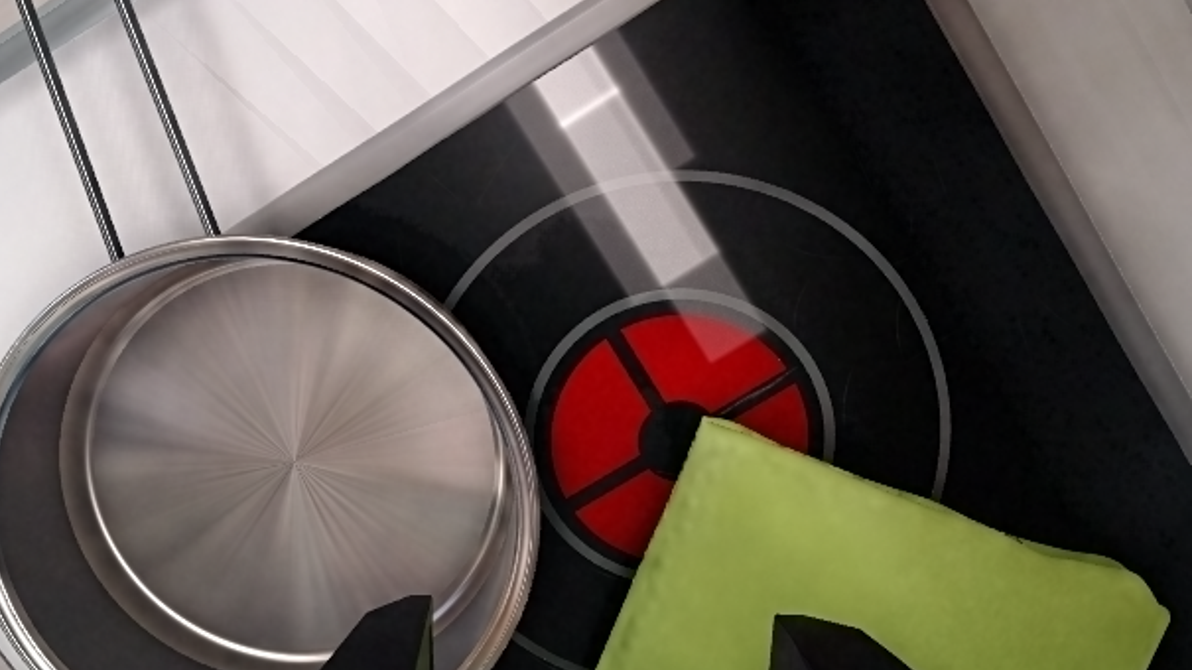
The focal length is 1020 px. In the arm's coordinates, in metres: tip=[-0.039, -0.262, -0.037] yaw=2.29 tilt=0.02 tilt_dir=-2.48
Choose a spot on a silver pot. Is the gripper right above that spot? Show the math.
Silver pot: pixel (201, 373)
Going straight down, the gripper lands at: (594, 498)
Error right in the picture ≈ -0.078 m
Error up in the picture ≈ 0.027 m
Picture right, in the arm's axes = (cos(yaw), sin(yaw)) = (cos(2.29), sin(2.29)) = (-0.659, 0.752)
Picture up, in the arm's axes = (-sin(yaw), cos(yaw)) = (-0.752, -0.659)
Move = error right * picture right + error up * picture up = -0.078 * (-0.659, 0.752) + 0.027 * (-0.752, -0.659) = (0.031, -0.076) m
Goal = tip + move = (-0.039, -0.262) + (0.031, -0.076) = (-0.008, -0.338) m
Length of the move = sqrt(0.031^2 + (-0.076)^2) = 0.082 m
Lined up (within 0.02 m)? 0.082 >= 0.02, so no
